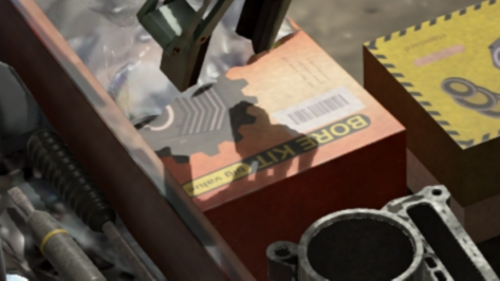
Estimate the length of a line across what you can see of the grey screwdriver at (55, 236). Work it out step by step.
Real size: about 1.8 cm
Endpoints: (40, 249), (64, 229)
Size in pixels = sqrt((64 - 40)^2 + (249 - 229)^2) = 31 px
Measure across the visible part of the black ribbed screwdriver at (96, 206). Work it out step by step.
Real size: about 1.9 cm
Endpoints: (81, 219), (107, 198)
Size in pixels = sqrt((107 - 81)^2 + (219 - 198)^2) = 33 px
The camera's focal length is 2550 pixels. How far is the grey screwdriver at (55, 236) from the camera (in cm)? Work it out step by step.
Depth = focal length * real size / size in pixels = 2550 * 1.8 / 31 = 148.1 cm
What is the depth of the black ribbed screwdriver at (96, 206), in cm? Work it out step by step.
Depth = focal length * real size / size in pixels = 2550 * 1.9 / 33 = 146.8 cm
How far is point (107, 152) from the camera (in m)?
1.47
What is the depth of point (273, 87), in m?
1.58
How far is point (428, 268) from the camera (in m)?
1.45
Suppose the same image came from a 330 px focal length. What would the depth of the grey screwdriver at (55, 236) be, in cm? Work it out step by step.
Depth = focal length * real size / size in pixels = 330 * 1.8 / 31 = 19.2 cm
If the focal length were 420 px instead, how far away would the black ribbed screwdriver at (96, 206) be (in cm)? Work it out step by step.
Depth = focal length * real size / size in pixels = 420 * 1.9 / 33 = 24.2 cm
